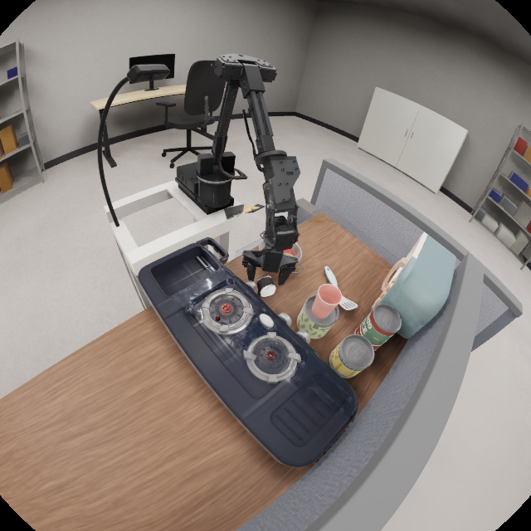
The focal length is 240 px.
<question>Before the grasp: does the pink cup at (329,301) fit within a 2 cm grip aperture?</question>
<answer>Nope</answer>
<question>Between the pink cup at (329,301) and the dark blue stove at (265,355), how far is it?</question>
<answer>From the dark blue stove at (265,355) to the pink cup at (329,301) it is 15.1 cm.</answer>
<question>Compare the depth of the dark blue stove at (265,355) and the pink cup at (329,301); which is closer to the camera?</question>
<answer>Comparing the dark blue stove at (265,355) with the pink cup at (329,301), the nearer to the camera is the dark blue stove.</answer>
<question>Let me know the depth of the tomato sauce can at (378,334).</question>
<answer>From the lens, the tomato sauce can at (378,334) is about 37.7 cm away.</answer>
